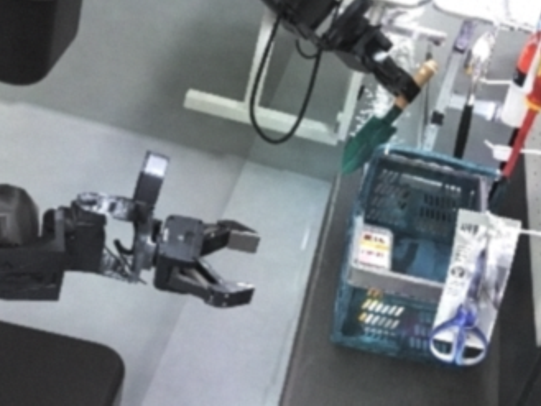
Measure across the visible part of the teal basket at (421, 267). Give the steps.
True span: about 29.8 cm
Edges: (388, 354), (440, 154)
Span in pixels = sqrt((440 - 388)^2 + (354 - 154)^2) = 207 px
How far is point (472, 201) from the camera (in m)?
1.608
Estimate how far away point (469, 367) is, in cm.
145.2
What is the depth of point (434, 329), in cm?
116.0
